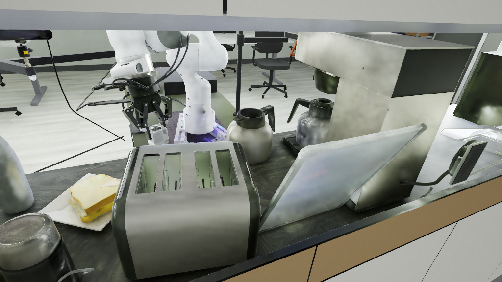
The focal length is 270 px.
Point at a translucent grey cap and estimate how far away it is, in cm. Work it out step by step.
Pixel: (25, 241)
Edges: (30, 213), (30, 266)
Apparent size = 266 - 213 = 53 px
Real size ≈ 8.7 cm
Distance from the camera = focal length × real size / apparent size = 270 × 8.7 / 53 = 44.3 cm
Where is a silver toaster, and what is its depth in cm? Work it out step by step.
Pixel: (193, 189)
Edges: (111, 217), (258, 194)
Apparent size = √((258 - 111)² + (217 - 194)²) = 149 px
Real size ≈ 26.7 cm
Distance from the camera = focal length × real size / apparent size = 270 × 26.7 / 149 = 48.4 cm
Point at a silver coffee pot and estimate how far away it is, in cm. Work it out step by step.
Pixel: (252, 124)
Edges: (250, 107), (250, 164)
Apparent size = 164 - 107 = 57 px
Real size ≈ 20.3 cm
Distance from the camera = focal length × real size / apparent size = 270 × 20.3 / 57 = 96.2 cm
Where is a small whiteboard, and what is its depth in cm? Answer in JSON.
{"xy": [325, 175], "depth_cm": 51.1}
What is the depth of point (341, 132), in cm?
75.0
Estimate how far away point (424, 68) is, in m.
0.589
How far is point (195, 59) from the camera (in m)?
1.083
